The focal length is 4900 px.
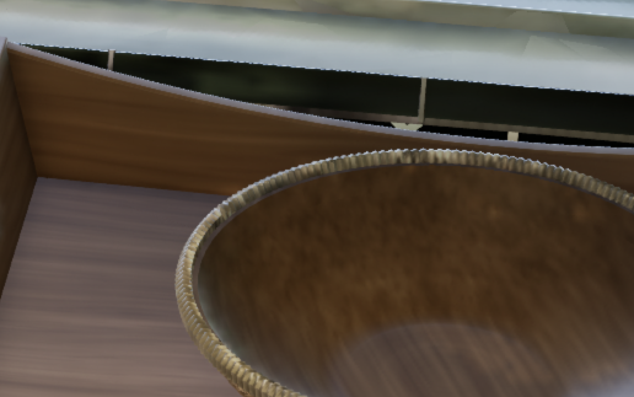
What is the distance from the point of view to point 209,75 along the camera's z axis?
2.493 metres

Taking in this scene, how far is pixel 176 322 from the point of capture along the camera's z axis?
2308 millimetres

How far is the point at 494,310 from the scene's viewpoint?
2.305 meters

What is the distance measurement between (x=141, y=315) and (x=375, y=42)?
27.2 centimetres

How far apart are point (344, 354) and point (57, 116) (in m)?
0.230

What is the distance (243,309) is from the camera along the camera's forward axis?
2.257m

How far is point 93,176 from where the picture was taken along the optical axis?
2.416 metres

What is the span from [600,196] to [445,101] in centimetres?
19.0

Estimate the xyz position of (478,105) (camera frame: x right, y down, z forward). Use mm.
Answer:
(82, -47, 2489)

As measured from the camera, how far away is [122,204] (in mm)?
2400

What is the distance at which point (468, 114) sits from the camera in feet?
8.177

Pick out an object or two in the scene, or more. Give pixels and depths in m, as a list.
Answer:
- brown wooden dish (549, 286): 2.308 m

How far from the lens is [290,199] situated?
2.309m

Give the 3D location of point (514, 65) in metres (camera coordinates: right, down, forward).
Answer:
(0.100, -0.068, 2.505)
